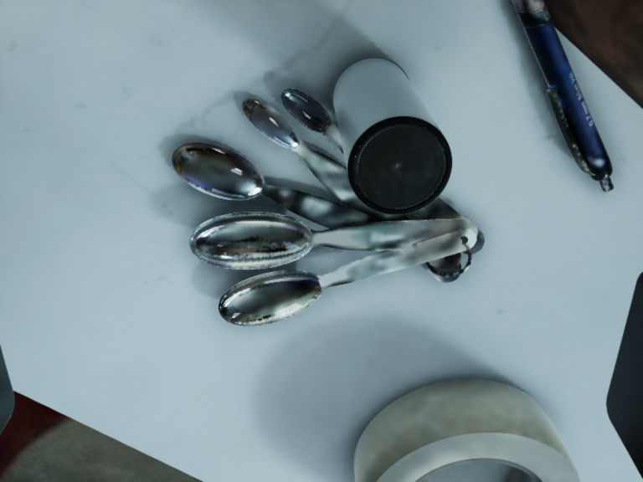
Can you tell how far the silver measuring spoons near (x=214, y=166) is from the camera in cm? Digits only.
27
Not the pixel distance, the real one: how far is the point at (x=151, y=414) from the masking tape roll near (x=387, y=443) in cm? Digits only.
12
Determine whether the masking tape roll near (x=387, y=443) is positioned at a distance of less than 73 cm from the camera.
Yes
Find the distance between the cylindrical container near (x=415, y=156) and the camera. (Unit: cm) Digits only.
20
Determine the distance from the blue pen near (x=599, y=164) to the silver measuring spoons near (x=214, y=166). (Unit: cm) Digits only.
16
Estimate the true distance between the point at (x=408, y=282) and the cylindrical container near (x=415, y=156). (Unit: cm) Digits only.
13
